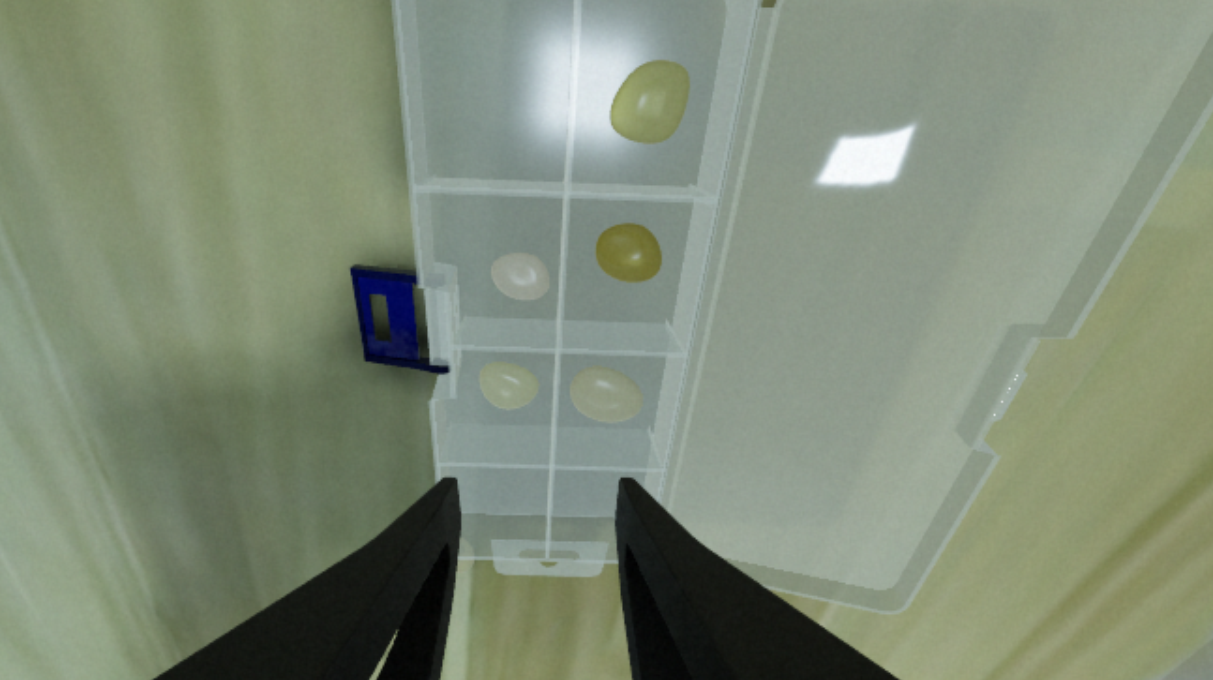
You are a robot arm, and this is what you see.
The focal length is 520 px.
Distance from camera: which is greater, the small pale pink pebble at (525, 270) or the yellow-green gemstone at (651, 88)?
Answer:
the small pale pink pebble
Now find how far the yellow-green gemstone at (651, 88) is from the small beige gemstone at (587, 390). Roughly is fine.
Answer:
approx. 7cm
I'm wondering whether the yellow-green gemstone at (651, 88) is less wide than 3.5cm. Reply YES or NO.
Answer:
YES
